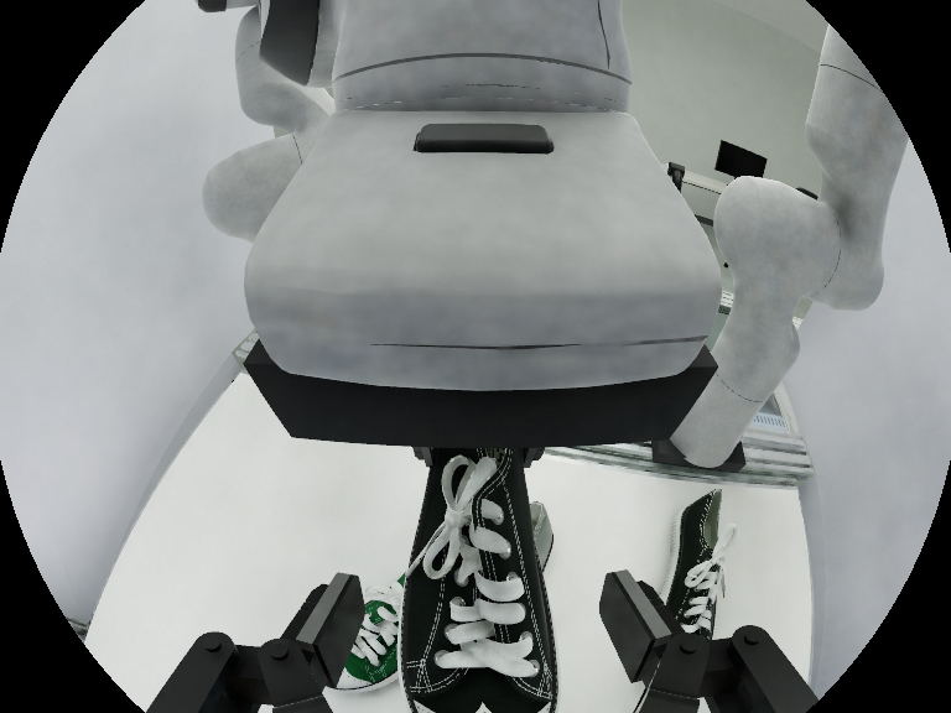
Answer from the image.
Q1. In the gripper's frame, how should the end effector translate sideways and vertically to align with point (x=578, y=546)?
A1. right: 128 mm, down: 162 mm

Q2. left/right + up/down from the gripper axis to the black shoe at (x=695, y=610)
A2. right: 236 mm, down: 196 mm

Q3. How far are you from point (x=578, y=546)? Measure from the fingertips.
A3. 334 mm

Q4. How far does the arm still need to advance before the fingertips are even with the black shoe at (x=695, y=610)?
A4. 130 mm

